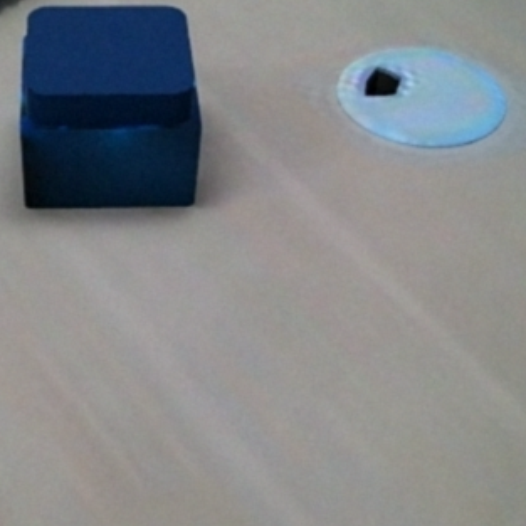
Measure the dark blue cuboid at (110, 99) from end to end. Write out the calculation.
Physical span ≈ 7.8 cm
Edge pixels: (110, 5), (110, 208)
Span in the image = 208 - 5 = 203 px
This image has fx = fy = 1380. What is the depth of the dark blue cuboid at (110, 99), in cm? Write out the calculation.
Distance from the camera = focal length × physical span / span in the image = 1380 × 7.8 / 203 = 53.0 cm
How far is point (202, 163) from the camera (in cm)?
53.5
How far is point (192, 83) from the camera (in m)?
0.488
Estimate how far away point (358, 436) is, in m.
0.435
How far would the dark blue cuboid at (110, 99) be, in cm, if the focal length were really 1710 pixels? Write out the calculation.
Distance from the camera = focal length × physical span / span in the image = 1710 × 7.8 / 203 = 65.7 cm
